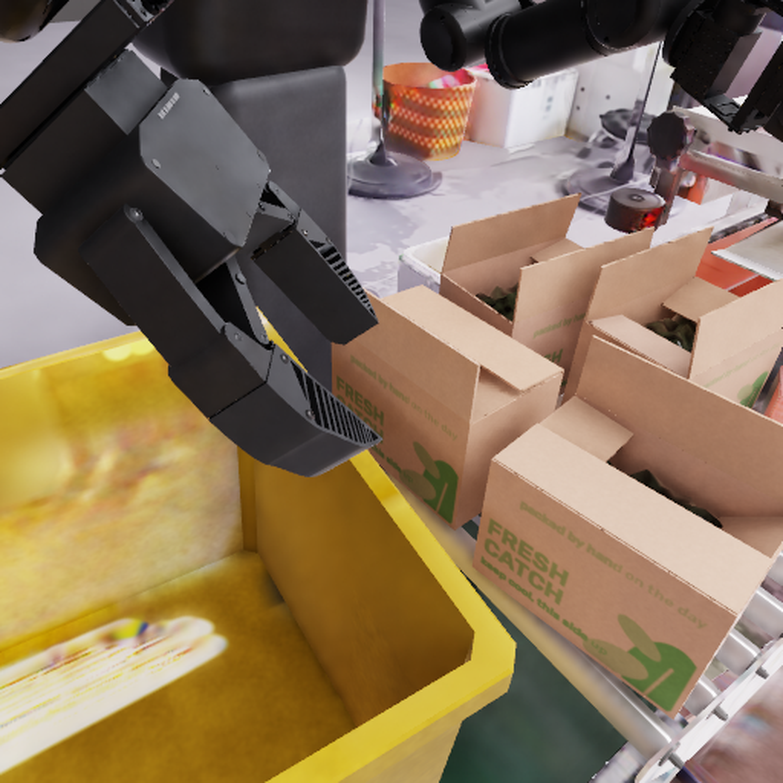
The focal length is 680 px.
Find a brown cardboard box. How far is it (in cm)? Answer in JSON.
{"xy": [658, 638], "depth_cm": 43.7}
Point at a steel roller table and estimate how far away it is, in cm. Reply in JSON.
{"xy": [754, 672], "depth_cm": 50.4}
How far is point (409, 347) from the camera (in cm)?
53.1
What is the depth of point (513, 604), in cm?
53.2
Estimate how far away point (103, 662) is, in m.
0.64
